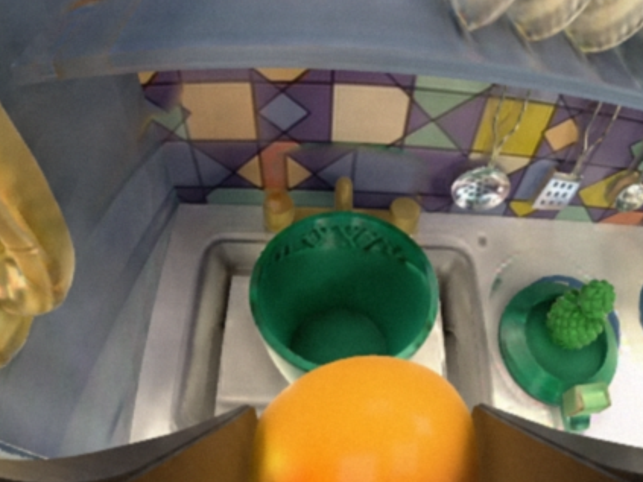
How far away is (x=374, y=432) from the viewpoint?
9.0cm

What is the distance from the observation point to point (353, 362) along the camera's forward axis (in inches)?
4.58

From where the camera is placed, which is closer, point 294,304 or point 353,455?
point 353,455

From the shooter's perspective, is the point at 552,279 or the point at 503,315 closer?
the point at 503,315

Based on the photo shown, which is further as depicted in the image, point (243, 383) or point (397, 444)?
point (243, 383)

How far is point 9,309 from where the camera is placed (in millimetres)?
132

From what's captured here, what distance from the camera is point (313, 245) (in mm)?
268

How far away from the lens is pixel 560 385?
27.1cm

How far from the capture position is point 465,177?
318 mm

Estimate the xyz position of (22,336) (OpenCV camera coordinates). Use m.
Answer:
(-0.117, 0.036, 0.146)

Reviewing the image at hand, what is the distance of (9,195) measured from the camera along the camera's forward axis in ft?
0.319

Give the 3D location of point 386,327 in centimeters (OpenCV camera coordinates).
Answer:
(4.5, 6.0, 30.4)

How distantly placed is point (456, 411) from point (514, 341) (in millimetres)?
223

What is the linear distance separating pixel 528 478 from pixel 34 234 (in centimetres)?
13.4

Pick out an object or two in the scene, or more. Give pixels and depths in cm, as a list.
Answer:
- green mug (347, 309): 32.3 cm
- silver slotted spatula (570, 183): 31.1 cm
- silver skimmer (488, 180): 32.2 cm
- green pineapple (587, 304): 25.6 cm

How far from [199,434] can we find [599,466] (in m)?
0.067

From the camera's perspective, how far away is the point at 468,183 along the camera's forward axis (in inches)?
12.85

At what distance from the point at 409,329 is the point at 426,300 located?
37 mm
